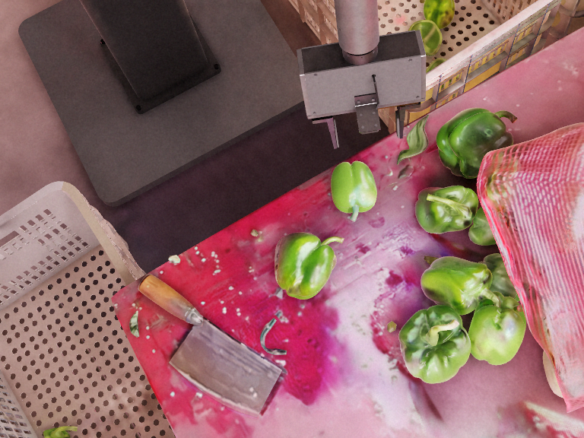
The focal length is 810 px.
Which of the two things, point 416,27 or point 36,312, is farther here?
point 416,27

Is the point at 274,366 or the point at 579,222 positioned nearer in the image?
the point at 579,222

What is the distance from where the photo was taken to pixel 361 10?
34.90 inches

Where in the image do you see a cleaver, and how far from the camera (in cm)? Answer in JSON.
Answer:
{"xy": [239, 391], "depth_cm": 114.3}

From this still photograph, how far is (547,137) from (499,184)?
84 mm

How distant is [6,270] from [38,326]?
0.509 feet

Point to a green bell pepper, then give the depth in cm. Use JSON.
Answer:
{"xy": [353, 177], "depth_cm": 116.5}

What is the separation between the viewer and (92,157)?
163.8 centimetres

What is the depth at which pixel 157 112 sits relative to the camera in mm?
1656

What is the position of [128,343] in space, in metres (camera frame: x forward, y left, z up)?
(1.543, 0.311, -0.236)

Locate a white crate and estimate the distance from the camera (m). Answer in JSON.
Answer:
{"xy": [120, 258], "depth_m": 1.300}

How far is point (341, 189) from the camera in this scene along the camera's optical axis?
116.3 cm

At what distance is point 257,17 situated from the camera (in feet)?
5.59

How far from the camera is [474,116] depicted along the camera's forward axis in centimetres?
116.1

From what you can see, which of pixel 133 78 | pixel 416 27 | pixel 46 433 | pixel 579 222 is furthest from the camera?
pixel 416 27

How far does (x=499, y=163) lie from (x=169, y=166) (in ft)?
2.55

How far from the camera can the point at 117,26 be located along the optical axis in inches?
55.46

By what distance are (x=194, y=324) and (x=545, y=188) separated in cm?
52.0

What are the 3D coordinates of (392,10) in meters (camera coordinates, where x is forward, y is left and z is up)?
(1.720, -0.213, 0.441)

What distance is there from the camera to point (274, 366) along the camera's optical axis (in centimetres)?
114.9
